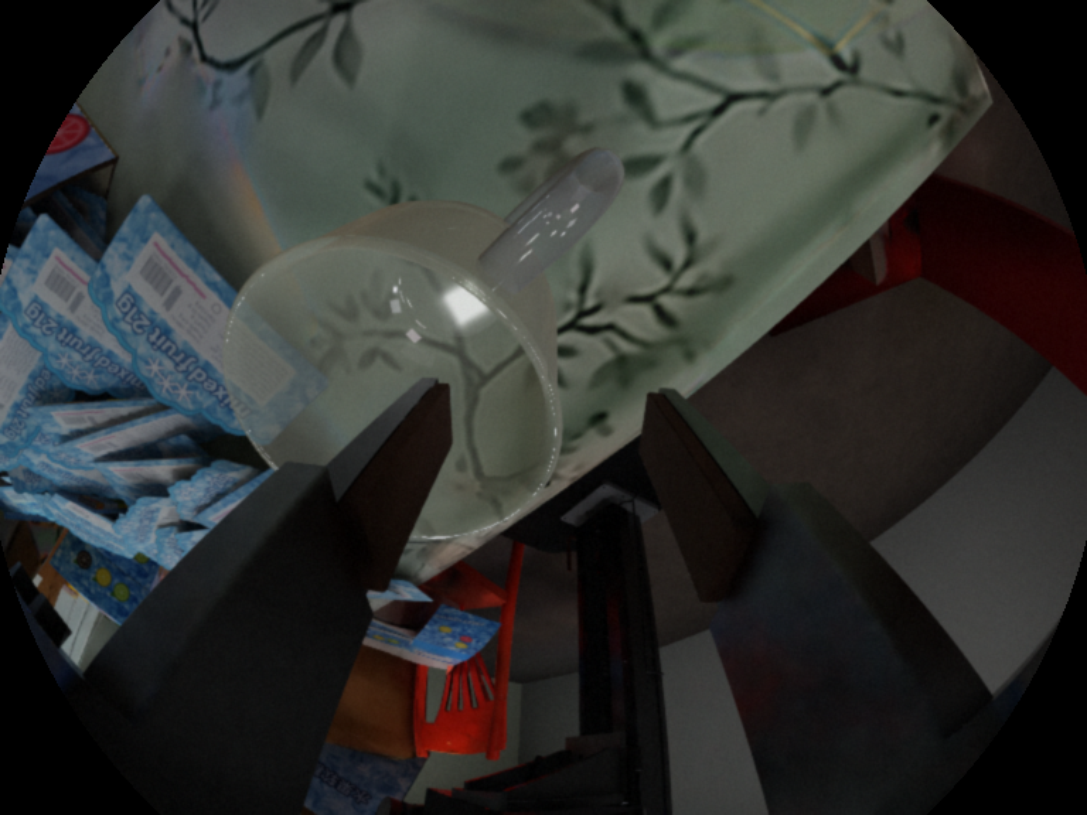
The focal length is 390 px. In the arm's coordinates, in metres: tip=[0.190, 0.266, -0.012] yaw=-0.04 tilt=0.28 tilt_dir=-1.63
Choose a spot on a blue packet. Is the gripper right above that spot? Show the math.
Blue packet: pixel (162, 338)
Spot straight below the gripper: (550, 310)
Offset right in the image ≈ -0.193 m
Offset up in the image ≈ -0.001 m
Image right, in the arm's axes = (cos(yaw), sin(yaw)) = (cos(-0.04), sin(-0.04)) = (0.999, -0.040)
Image up, in the arm's axes = (-sin(yaw), cos(yaw)) = (0.040, 0.999)
Move = offset right × image right + offset up × image up = -0.193 × (0.999, -0.040) + (-0.001) × (0.040, 0.999) = (-0.193, 0.007) m
Target = tip + move = (0.190, 0.266) + (-0.193, 0.007) = (-0.003, 0.273) m
Distance to move = √((-0.193)² + 0.007²) = 0.193 m
Lined up (within 0.02 m)? 0.193 ≥ 0.02, so no
